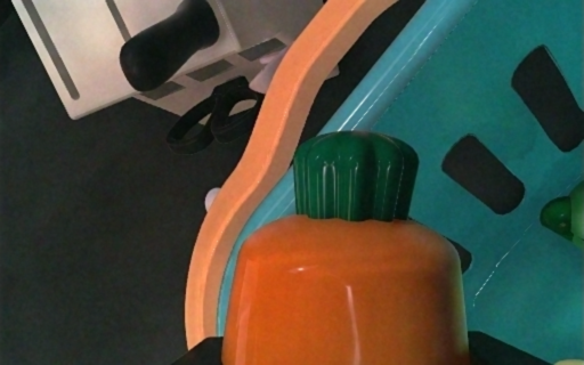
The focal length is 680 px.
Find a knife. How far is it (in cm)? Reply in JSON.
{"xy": [156, 47], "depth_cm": 17.1}
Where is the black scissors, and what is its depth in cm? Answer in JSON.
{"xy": [232, 87], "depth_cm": 26.9}
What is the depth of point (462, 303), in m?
0.089
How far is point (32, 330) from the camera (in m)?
0.364
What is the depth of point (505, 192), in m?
0.274
